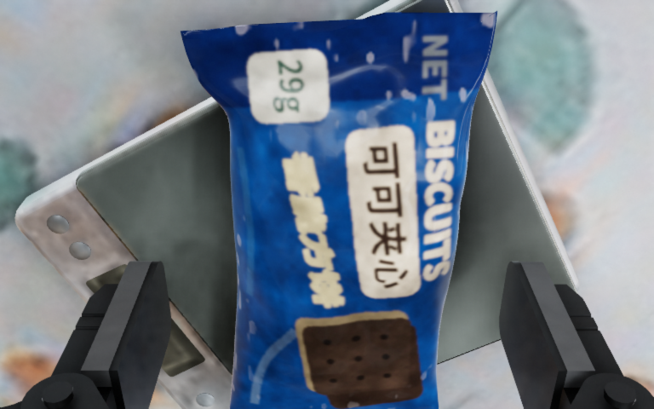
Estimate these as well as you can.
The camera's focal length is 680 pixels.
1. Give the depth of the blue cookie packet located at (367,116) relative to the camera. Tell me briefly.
Approximately 137 millimeters.
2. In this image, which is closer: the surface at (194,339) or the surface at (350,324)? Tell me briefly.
It looks like the surface at (350,324) is nearer.
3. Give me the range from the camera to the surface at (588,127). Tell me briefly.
About 176 millimeters.
